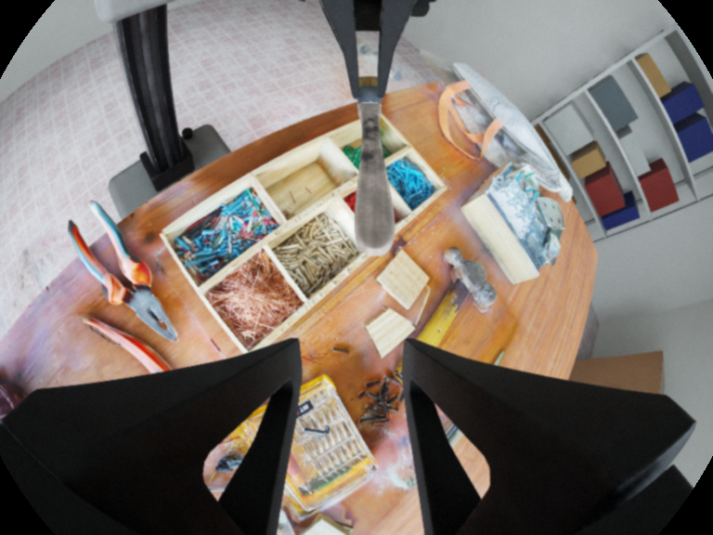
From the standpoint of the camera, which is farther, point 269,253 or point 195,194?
point 195,194

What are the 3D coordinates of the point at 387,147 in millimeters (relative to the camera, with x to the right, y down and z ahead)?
(42, -163, 352)

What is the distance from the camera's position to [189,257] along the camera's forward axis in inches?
8.45

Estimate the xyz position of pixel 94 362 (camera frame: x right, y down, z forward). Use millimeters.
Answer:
(-267, 97, 181)

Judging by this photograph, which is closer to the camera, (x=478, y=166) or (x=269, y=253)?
(x=269, y=253)

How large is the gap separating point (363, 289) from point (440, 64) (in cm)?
68.1

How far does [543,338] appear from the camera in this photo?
44.9cm

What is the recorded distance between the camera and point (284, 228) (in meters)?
0.24

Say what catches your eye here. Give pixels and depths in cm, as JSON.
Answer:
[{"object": "tote bag", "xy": [506, 144], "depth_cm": 49.7}, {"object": "wooden block", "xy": [394, 325], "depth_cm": 32.0}, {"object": "yellow bit case", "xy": [338, 451], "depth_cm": 23.6}, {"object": "ball peen hammer", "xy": [472, 280], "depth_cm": 35.3}, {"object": "wooden compartment box", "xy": [317, 154], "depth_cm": 30.7}, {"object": "wooden crate", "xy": [474, 212], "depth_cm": 40.4}]

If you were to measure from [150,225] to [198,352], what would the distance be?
0.474 ft

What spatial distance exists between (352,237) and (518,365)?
1.195 feet

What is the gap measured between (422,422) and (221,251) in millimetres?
219

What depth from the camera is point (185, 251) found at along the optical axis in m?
0.22

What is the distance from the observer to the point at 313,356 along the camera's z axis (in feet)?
0.92

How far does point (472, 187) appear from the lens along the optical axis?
0.46 meters

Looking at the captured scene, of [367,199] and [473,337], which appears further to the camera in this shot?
[473,337]

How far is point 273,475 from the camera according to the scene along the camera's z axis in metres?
0.05

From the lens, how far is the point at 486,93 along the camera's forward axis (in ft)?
1.59
